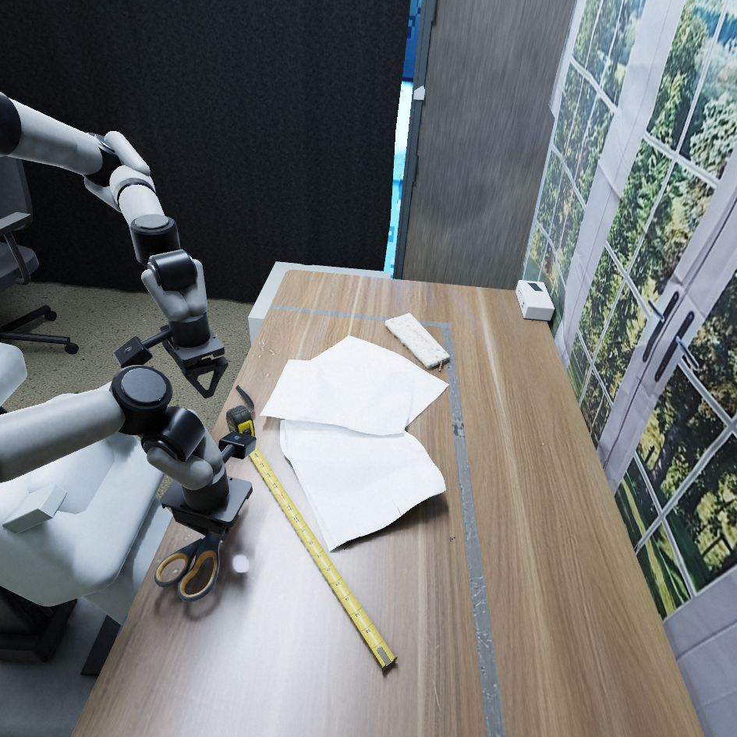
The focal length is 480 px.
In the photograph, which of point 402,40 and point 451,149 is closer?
point 402,40

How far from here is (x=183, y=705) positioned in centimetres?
55.8

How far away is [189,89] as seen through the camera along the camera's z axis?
2.150m

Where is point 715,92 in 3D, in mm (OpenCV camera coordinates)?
(427, -340, 592)

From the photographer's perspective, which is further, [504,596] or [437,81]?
[437,81]

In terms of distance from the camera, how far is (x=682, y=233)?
2.174 feet

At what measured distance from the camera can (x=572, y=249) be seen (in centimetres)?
109.1

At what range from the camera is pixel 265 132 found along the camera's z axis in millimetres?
2241

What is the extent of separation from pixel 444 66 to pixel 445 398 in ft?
5.667

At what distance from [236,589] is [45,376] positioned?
2.074m

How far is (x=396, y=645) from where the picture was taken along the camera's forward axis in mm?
623

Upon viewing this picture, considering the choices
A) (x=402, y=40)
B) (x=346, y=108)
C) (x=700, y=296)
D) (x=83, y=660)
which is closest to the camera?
(x=700, y=296)

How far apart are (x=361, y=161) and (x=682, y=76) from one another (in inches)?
70.12

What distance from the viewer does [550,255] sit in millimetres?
1317

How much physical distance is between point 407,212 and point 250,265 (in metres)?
0.909

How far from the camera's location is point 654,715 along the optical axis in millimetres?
580

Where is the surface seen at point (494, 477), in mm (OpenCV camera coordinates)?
(223, 194, 849)
